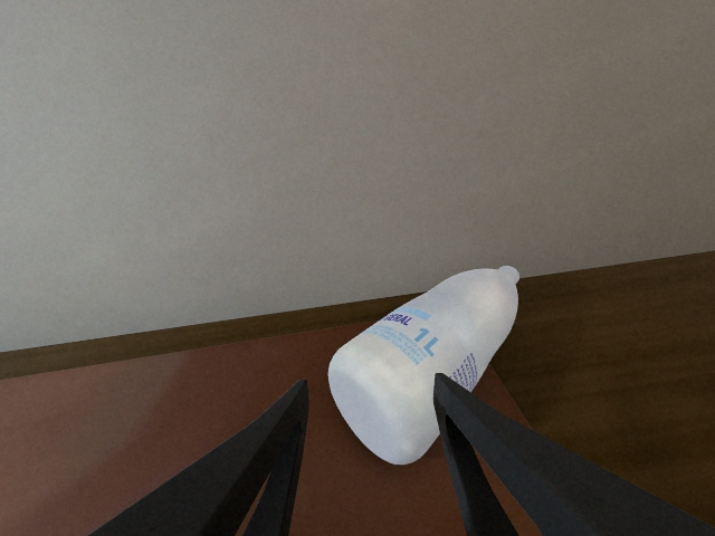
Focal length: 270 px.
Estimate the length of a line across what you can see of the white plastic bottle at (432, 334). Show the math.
Physical size ~ 17.7 cm
Endpoints: (356, 435), (481, 269)
Apparent size = sqrt((481 - 356)**2 + (435 - 269)**2) = 208 px
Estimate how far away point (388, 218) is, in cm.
34.0
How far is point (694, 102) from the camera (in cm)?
30.8
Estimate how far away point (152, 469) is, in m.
0.201
